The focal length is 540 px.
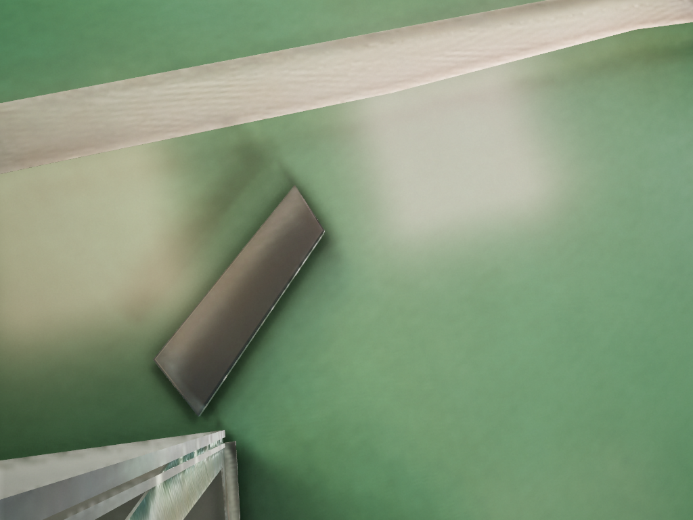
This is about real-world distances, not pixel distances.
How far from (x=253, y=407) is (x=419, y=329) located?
0.322ft

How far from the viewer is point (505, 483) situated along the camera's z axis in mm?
285

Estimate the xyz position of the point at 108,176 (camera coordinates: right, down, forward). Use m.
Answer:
(-0.130, -0.046, 0.294)

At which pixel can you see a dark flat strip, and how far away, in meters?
(210, 360), 0.271 meters

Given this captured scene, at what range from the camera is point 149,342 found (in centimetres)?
27.8

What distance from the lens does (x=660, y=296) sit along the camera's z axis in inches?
12.61

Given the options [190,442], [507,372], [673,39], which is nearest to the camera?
[190,442]

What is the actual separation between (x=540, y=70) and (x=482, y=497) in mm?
258

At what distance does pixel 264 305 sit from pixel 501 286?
135 mm

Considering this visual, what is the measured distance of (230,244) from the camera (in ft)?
0.967

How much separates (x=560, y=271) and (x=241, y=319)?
0.185 m

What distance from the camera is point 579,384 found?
0.302 metres

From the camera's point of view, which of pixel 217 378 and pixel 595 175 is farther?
pixel 595 175

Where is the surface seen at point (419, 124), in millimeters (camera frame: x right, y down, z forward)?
(44, -81, 325)

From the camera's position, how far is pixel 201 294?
287 millimetres

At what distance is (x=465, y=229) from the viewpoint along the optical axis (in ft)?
1.030

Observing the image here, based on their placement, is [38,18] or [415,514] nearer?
[415,514]

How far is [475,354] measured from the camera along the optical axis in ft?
0.980
